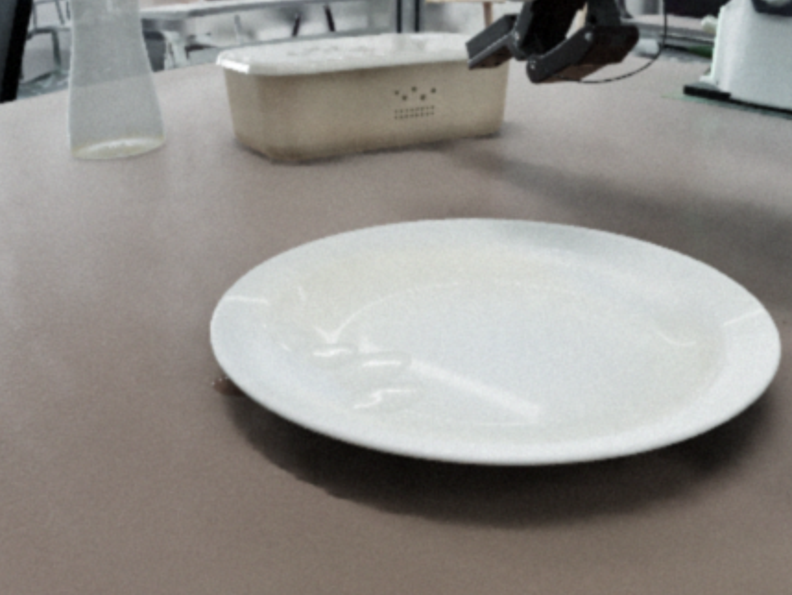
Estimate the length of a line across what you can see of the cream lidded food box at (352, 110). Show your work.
Actual span ≈ 19.1 cm
Edges: (231, 114), (505, 106)
Span in the image = √((505 − 231)² + (114 − 106)²) = 274 px
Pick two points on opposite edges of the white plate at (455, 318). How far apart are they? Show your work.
Actual span ≈ 17.8 cm
Edges: (210, 330), (780, 353)
Span in the image = √((780 − 210)² + (353 − 330)²) = 570 px
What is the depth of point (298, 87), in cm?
52.1
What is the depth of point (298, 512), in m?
0.223
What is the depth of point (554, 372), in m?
0.275
